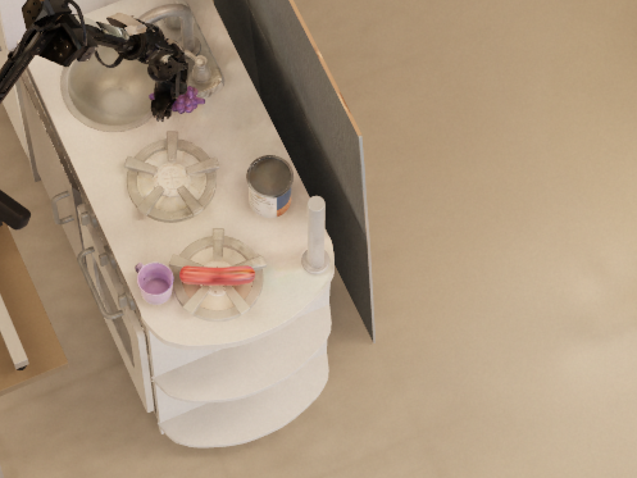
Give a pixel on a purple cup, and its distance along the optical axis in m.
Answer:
(154, 282), 3.785 m

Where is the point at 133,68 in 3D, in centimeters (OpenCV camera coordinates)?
(-27.8, -25.6, 396.6)

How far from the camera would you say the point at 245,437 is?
416.3 centimetres

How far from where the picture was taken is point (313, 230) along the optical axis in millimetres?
3669

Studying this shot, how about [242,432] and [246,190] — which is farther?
[242,432]

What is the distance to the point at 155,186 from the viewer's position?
3.83 m

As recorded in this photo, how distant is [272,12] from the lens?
382.3cm

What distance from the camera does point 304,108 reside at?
3920 mm

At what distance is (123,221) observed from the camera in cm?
382.4

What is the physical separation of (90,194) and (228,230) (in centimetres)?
21.0

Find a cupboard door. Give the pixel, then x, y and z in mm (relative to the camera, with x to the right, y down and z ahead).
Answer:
[37,122], at (-427, -177, 4012)

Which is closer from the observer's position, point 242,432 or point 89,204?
point 89,204

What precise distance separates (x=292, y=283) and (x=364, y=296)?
383mm

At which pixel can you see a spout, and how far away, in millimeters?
(187, 13), 3805 millimeters

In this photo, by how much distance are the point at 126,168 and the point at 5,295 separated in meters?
0.30

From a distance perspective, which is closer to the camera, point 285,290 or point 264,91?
point 285,290

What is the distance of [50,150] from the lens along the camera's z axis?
3995 millimetres

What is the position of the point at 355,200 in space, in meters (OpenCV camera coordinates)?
(0.054, -0.056, 3.813)

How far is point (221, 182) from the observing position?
12.631 feet

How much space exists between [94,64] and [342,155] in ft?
1.48
